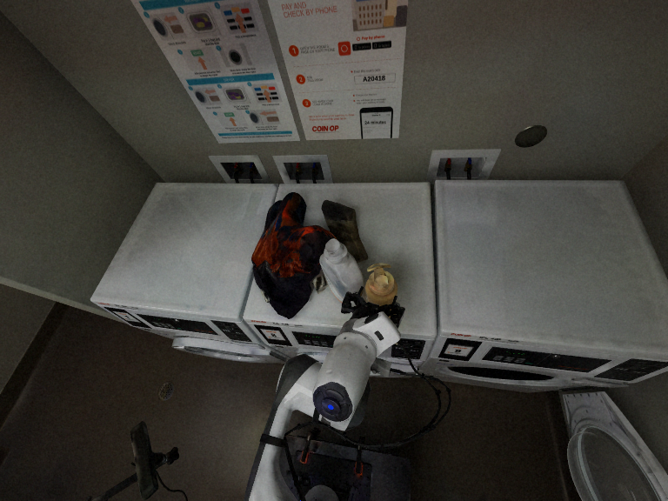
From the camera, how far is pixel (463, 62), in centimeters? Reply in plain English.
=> That's 90.0 cm.
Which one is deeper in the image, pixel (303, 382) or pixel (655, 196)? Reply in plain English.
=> I'd go with pixel (655, 196).
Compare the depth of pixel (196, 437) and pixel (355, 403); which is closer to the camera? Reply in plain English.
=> It's pixel (355, 403).
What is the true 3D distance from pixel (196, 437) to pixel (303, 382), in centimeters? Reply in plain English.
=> ~187.4 cm
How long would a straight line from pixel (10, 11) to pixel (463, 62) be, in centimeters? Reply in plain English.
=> The distance is about 152.5 cm.
